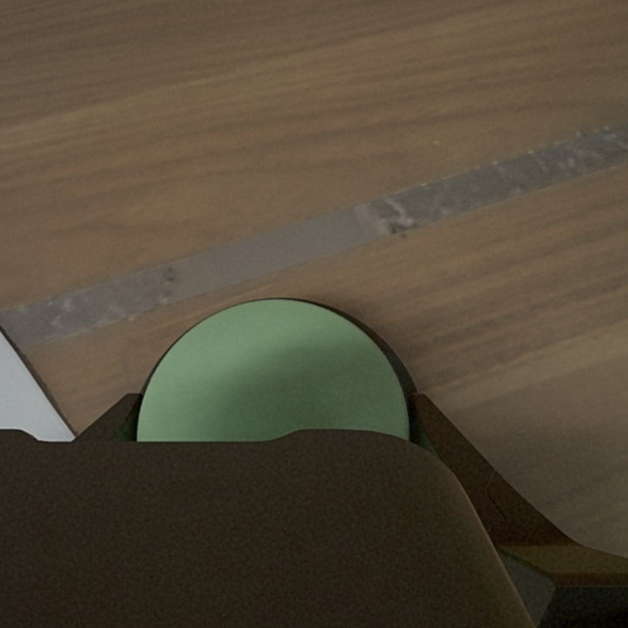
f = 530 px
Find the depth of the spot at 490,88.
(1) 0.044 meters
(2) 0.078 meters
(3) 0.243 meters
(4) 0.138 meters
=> 3
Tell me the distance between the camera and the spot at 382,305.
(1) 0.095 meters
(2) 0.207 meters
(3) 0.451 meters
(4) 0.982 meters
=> 2
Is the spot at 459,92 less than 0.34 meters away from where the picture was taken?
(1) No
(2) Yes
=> 2
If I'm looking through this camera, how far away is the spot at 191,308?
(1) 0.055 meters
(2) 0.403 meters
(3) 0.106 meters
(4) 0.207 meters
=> 4
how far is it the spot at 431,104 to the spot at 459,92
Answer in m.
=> 0.015 meters
